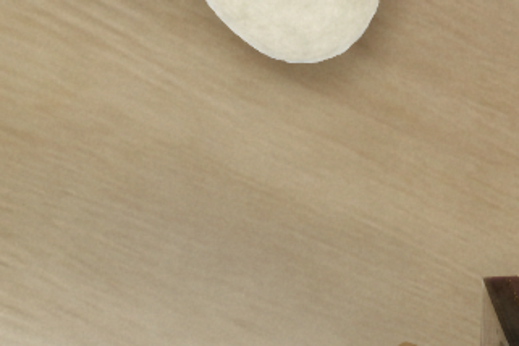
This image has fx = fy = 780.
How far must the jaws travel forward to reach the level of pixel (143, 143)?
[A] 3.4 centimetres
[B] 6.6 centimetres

A

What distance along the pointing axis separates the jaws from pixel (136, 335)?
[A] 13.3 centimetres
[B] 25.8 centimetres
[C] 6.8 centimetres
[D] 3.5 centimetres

D

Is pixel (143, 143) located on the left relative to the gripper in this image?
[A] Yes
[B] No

A

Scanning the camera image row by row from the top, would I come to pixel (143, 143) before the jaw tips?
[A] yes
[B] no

A

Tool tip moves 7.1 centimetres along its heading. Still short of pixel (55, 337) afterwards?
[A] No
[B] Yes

A

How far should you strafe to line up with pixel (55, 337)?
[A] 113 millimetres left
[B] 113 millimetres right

A

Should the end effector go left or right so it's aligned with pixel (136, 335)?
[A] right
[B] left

B

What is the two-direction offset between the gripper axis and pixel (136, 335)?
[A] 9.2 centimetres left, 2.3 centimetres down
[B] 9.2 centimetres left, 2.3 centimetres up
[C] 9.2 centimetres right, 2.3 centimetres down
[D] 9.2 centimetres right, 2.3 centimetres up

A

